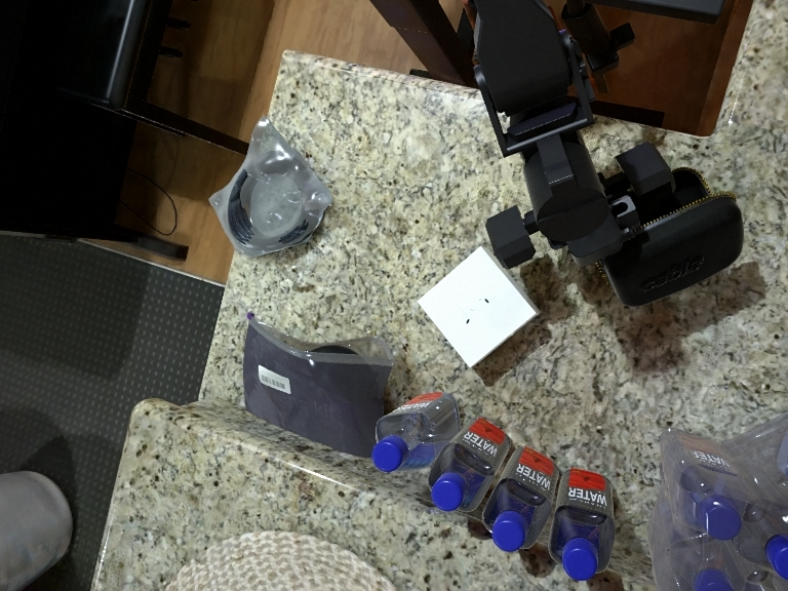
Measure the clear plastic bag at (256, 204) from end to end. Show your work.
Physical span ≈ 14.5 cm
Edges: (225, 234), (304, 159)
Span in pixels = sqrt((304 - 225)^2 + (234 - 159)^2) = 109 px
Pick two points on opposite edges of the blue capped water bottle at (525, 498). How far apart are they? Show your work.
Physical span ≈ 5.8 cm
Edges: (497, 484), (551, 511)
Span in pixels = sqrt((551 - 497)^2 + (511 - 484)^2) = 60 px
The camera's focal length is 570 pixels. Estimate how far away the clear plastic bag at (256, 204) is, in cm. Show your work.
Depth = focal length * physical span / span in pixels = 570 * 14.5 / 109 = 75.8 cm
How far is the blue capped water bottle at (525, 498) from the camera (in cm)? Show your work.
Depth = focal length * physical span / span in pixels = 570 * 5.8 / 60 = 55.1 cm
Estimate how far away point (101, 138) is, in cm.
173.4
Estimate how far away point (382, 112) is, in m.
0.728
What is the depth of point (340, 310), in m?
0.744
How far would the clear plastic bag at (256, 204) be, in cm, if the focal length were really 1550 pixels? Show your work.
Depth = focal length * physical span / span in pixels = 1550 * 14.5 / 109 = 206.2 cm
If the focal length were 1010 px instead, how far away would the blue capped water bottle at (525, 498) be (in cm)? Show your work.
Depth = focal length * physical span / span in pixels = 1010 * 5.8 / 60 = 97.6 cm
